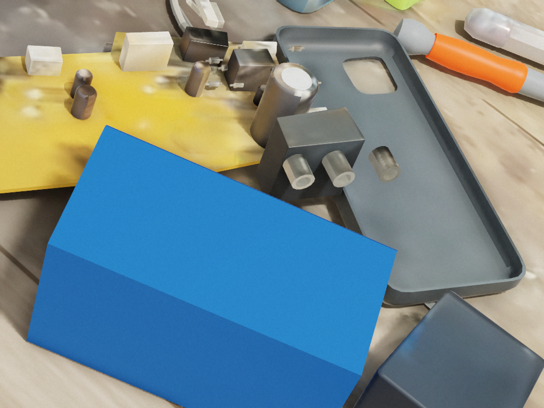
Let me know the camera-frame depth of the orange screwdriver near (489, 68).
About 0.463 m
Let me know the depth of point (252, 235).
About 0.313 m
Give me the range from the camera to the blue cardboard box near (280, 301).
About 0.300 m
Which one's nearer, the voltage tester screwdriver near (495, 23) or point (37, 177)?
Point (37, 177)
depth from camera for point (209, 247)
About 0.305 m
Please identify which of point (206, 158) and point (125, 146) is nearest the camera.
Point (125, 146)
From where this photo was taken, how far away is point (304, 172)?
About 0.355 m
